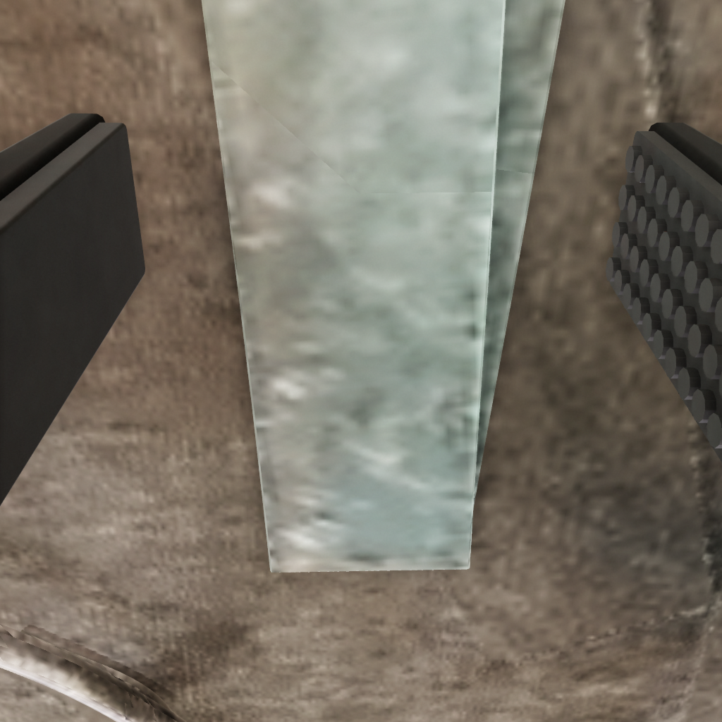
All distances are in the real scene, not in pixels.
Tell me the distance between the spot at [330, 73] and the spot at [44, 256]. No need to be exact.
5 cm

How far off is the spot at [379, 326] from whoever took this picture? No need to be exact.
13 cm

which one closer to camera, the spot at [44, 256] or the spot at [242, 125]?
The spot at [44, 256]

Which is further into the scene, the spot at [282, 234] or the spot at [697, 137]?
The spot at [282, 234]

